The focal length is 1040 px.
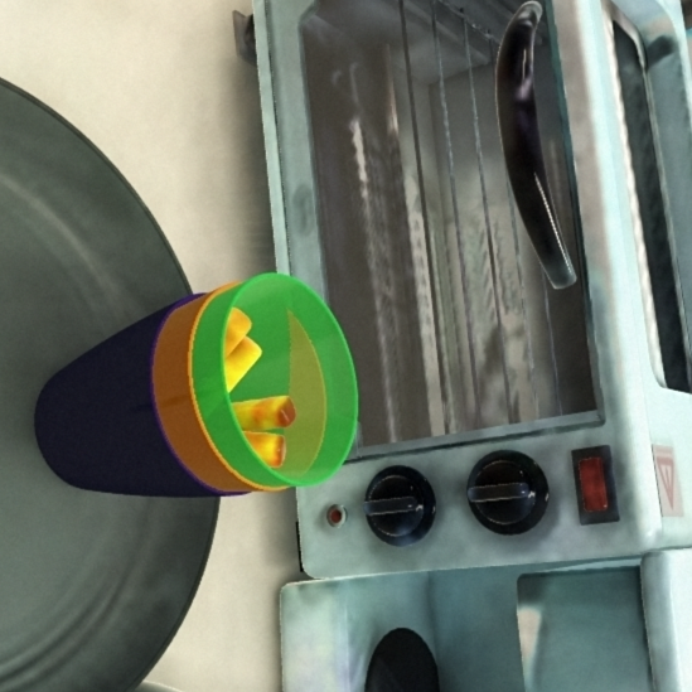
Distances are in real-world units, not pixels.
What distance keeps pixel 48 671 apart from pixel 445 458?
194 millimetres

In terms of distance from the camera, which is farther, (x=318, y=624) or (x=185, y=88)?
(x=185, y=88)

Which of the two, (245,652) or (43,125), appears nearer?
(43,125)

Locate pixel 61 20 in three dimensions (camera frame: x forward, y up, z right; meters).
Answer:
(0.483, 0.150, -0.132)

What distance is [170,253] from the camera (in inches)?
18.10

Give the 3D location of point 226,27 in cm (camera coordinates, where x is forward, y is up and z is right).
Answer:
(59.4, 18.0, -6.8)

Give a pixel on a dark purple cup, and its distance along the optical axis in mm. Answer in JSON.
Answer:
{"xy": [105, 391], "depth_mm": 375}

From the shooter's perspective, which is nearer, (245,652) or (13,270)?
(13,270)

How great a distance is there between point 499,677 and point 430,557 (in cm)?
12.0

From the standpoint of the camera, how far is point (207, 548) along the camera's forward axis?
44.1 centimetres

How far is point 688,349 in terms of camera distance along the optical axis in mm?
577

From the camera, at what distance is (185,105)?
0.549m

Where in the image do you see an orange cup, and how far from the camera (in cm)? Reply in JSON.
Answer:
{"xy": [169, 383], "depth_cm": 35.5}

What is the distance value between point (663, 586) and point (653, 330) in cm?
16.0

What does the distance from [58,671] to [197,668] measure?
9.5 centimetres

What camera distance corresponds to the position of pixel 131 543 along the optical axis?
442 millimetres

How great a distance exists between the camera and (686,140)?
0.594 m

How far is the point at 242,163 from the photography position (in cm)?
58.1

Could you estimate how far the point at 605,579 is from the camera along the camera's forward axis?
430mm
